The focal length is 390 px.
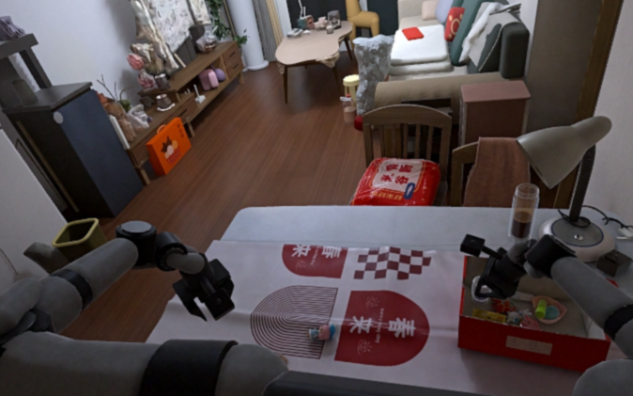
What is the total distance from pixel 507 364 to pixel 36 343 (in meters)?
0.839

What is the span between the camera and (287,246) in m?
1.254

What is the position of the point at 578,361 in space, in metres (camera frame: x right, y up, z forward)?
(0.510, -0.319, 0.773)

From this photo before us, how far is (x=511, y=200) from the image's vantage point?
1529 millimetres

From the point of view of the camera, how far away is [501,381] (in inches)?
31.84

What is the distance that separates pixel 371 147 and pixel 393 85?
86.0cm

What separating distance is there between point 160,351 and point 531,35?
2596 millimetres

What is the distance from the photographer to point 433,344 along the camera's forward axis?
2.923 feet

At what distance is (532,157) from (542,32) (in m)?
1.783

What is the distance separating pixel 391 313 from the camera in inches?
38.70

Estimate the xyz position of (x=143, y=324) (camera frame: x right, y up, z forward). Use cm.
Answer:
(-92.4, -67.1, 208.9)

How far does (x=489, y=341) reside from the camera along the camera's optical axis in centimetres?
82.6

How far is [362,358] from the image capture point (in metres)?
0.903

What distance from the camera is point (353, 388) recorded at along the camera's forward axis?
0.232 metres

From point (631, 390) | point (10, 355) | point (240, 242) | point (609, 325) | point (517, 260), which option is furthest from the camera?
point (240, 242)

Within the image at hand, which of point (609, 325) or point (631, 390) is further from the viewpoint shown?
point (609, 325)

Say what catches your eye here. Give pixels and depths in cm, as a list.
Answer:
- black power adapter (611,261): 95.8 cm
- pink dish (557,305): 90.6 cm
- clear bottle (524,193): 107.2 cm
- desk lamp (538,149): 84.3 cm

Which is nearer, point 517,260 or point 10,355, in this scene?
point 10,355
